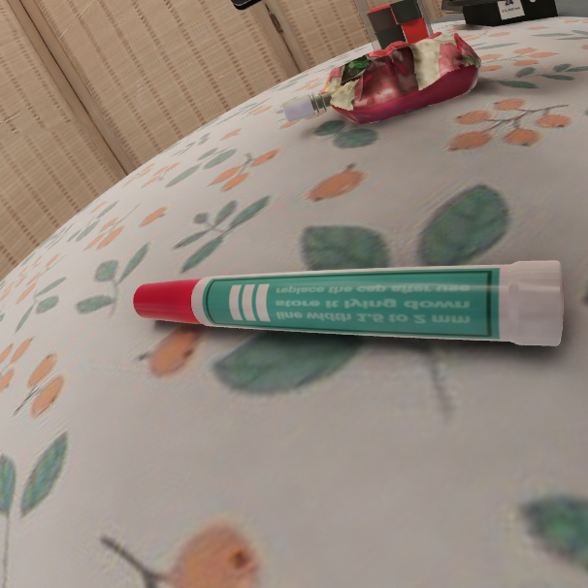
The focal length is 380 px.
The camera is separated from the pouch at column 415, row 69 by 190 millimeters.
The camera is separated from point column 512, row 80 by 189 millimeters.
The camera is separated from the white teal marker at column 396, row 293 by 79 millimeters.
